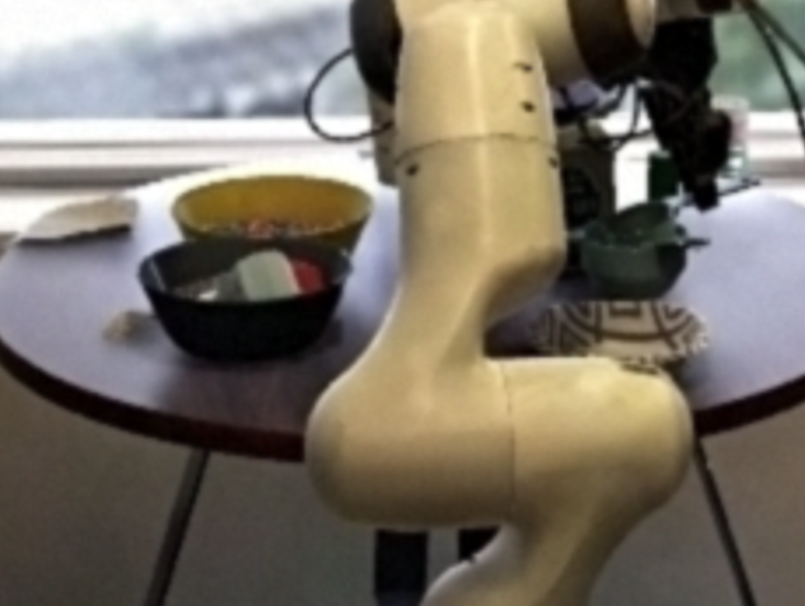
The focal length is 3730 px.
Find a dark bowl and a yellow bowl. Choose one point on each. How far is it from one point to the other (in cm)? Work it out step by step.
Dark bowl: pixel (225, 320), depth ≈ 296.2 cm
Yellow bowl: pixel (187, 211), depth ≈ 322.1 cm
Difference in the image plane ≈ 10.5 cm
Depth difference = 322.1 - 296.2 = 25.9 cm
Total distance = sqrt(difference in the image plane^2 + depth difference^2) = sqrt(10.5^2 + 25.9^2) = 27.9 cm
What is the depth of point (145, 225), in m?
3.35
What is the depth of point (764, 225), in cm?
337.6
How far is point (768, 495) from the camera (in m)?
4.12
